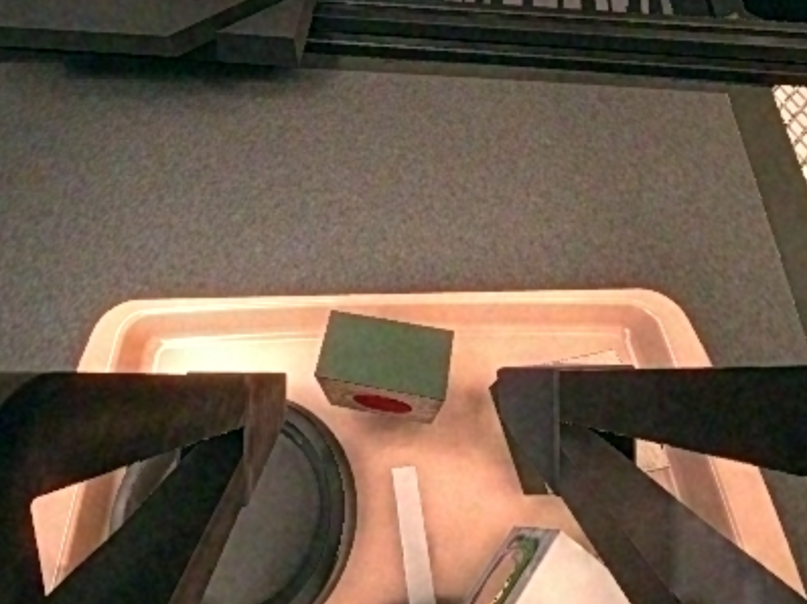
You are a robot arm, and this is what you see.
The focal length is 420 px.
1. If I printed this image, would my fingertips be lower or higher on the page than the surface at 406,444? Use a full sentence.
The fingertips are higher in the image.
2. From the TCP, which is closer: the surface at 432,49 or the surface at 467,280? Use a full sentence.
Measured against the surface at 432,49 and the surface at 467,280, the gripper tips sit closer to the surface at 467,280.
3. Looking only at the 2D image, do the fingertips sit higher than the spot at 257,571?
Yes.
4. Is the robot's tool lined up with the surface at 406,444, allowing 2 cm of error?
no
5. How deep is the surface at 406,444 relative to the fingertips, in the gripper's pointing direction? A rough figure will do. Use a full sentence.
Along the gripper's pointing direction, the surface at 406,444 lies ahead of the fingertips by 3 cm.
